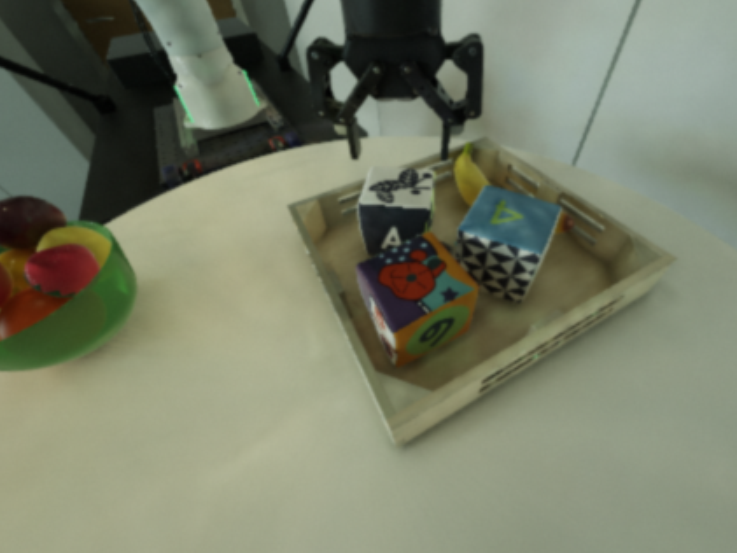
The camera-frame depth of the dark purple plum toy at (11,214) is 31 centimetres.
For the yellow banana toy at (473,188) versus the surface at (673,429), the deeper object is the yellow banana toy at (473,188).
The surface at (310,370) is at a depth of 31 centimetres.
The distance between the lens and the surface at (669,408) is 24 centimetres.
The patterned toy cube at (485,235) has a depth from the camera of 27 centimetres.
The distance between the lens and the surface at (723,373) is 25 centimetres.
